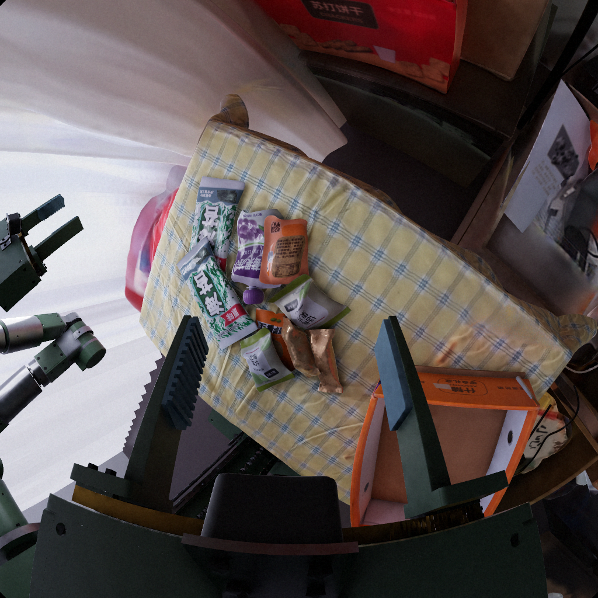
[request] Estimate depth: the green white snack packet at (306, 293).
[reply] 33.3 centimeters.
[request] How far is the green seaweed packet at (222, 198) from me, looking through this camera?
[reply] 37.1 centimeters.
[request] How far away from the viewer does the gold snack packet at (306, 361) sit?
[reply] 34.7 centimeters.
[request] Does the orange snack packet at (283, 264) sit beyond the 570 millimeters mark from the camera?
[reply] Nope.
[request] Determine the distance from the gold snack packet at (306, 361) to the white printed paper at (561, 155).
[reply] 52.6 centimeters.
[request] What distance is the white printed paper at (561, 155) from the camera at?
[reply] 28.9 centimeters.
